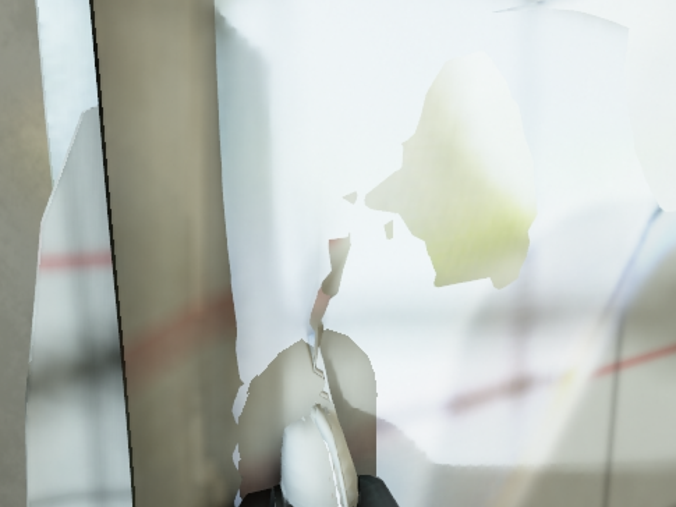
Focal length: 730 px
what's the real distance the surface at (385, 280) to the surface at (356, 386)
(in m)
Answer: approx. 0.015 m
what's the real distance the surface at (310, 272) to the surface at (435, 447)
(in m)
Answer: approx. 0.035 m
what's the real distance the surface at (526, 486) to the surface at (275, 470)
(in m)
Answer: approx. 0.047 m
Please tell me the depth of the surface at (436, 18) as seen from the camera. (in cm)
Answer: approx. 9.0 cm
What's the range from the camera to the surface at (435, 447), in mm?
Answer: approx. 104 mm
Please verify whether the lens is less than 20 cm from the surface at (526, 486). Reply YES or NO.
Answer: YES
